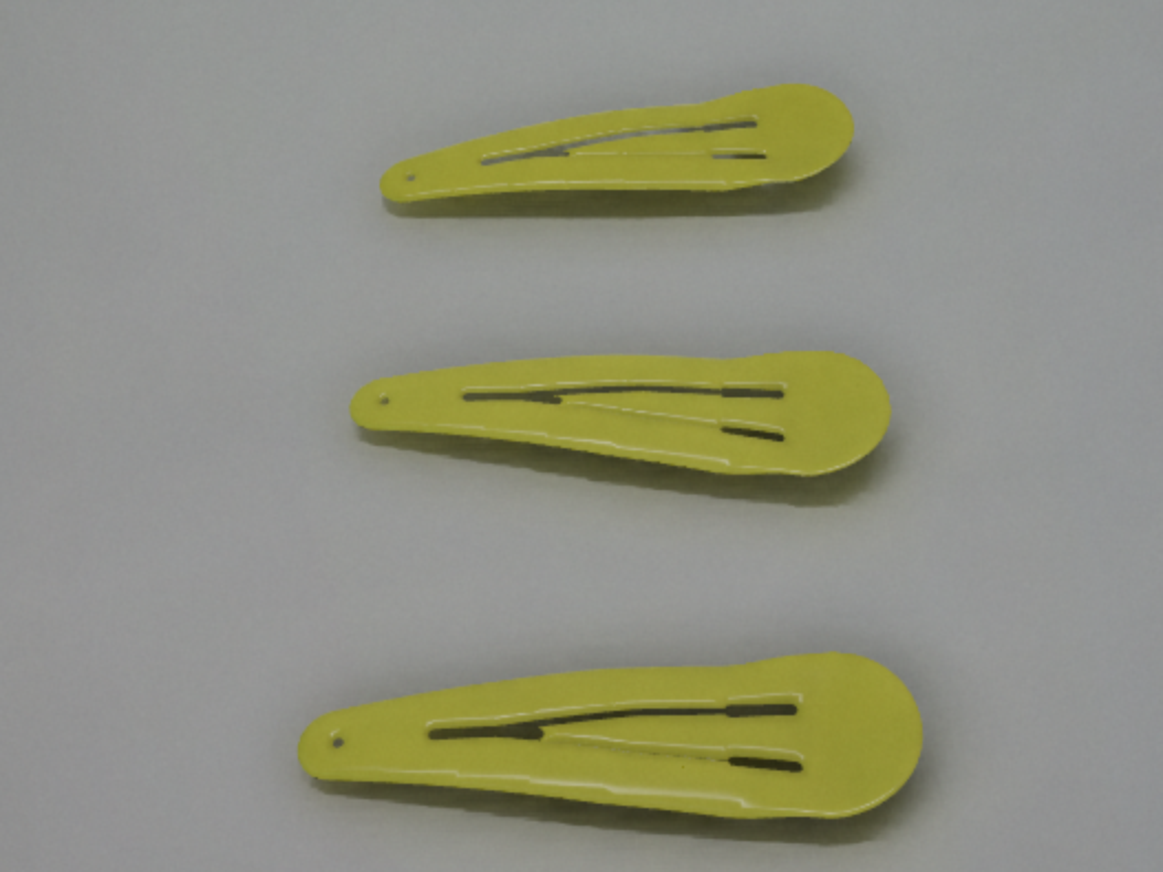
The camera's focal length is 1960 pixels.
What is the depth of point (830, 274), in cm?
17.9
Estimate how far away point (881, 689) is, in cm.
14.2
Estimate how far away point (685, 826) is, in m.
0.141
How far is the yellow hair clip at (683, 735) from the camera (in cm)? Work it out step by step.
Real span ~ 4.5 cm
Opposite edges: (302, 735), (921, 735)
Apparent span = 921 - 302 = 619 px
Distance = focal length * real span / apparent span = 1960 * 4.5 / 619 = 14.2 cm
